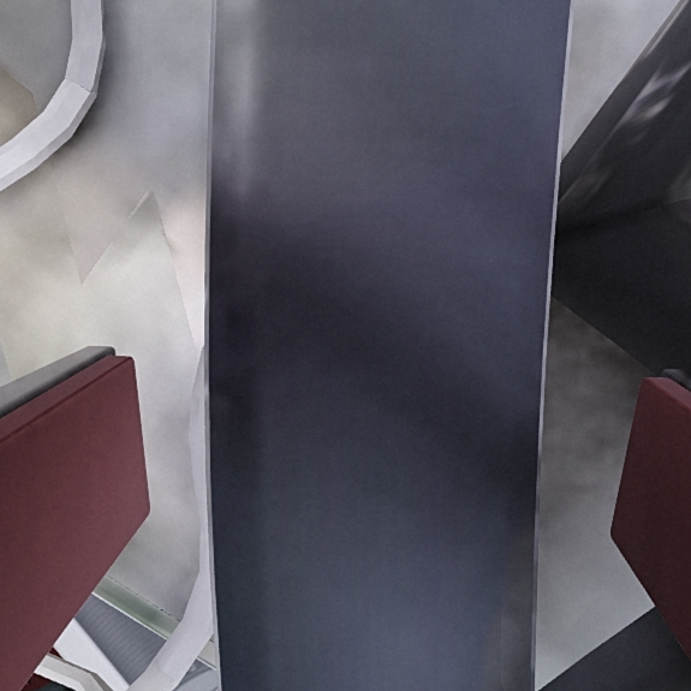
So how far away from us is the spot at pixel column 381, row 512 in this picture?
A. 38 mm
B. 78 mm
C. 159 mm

B.

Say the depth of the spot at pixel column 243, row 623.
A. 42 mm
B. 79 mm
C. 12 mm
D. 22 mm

B.

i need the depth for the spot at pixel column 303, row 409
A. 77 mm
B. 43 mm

A.

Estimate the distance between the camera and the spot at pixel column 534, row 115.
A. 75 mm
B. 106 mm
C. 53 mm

A.

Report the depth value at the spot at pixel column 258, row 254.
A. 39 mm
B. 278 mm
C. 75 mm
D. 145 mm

C.

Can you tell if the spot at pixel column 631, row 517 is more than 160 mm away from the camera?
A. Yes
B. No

B.

